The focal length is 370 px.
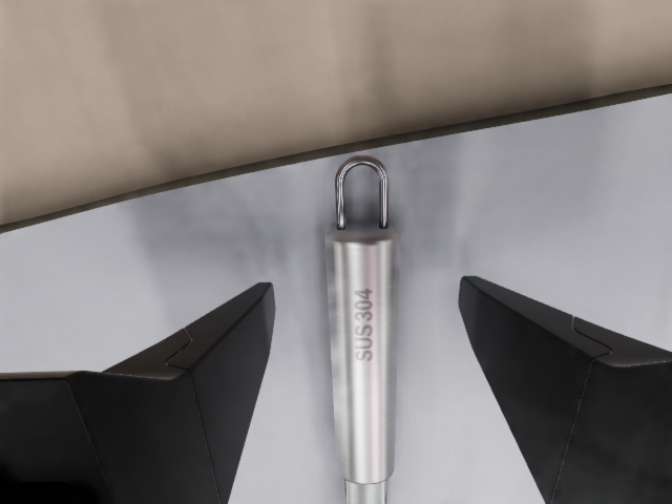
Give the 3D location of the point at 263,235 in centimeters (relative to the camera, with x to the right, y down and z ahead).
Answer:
(-2.3, -0.5, 11.8)

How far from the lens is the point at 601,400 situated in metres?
0.06

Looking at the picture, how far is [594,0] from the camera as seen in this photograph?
0.11m

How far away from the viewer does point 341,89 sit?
0.387 ft

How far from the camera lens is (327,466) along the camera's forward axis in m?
0.16

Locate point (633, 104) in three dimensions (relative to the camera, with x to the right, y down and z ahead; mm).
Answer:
(80, -40, 99)

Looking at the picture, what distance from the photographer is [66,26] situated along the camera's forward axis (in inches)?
4.44

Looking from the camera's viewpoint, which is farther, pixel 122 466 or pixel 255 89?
pixel 255 89

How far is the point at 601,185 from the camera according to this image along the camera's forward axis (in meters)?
0.11

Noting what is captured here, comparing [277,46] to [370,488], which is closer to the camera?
[277,46]

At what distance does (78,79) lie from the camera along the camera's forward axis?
119mm

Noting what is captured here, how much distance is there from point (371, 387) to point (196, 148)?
0.10 m

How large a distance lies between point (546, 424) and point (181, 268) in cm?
11.0

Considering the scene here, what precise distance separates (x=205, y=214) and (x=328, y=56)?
2.44 inches

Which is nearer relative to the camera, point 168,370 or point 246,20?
point 168,370

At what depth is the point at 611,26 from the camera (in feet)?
0.36

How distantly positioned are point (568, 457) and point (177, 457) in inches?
2.67
